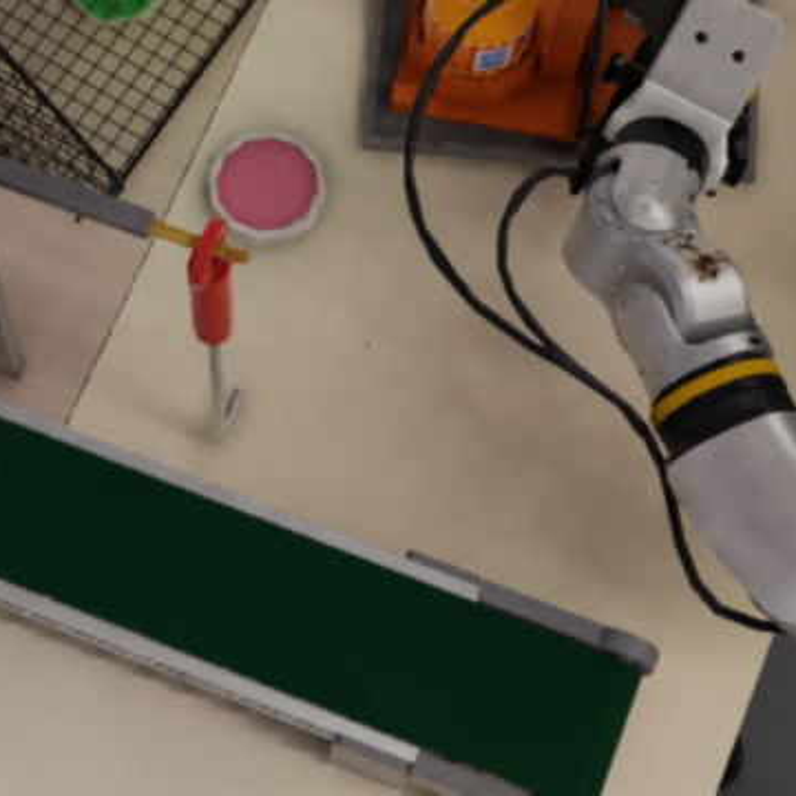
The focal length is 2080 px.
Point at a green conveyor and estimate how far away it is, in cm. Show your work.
Position in the image: (244, 604)
Opposite edges: (188, 682), (258, 499)
Apparent size = √((258 - 188)² + (682 - 499)²) = 196 px
Actual size ≈ 10.1 cm
Distance = focal length · actual size / apparent size = 2080 · 10.1 / 196 = 107.2 cm
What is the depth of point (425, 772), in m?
1.031
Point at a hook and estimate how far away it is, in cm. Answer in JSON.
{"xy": [204, 273], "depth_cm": 87.7}
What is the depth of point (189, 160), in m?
1.221
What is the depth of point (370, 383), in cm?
117.4
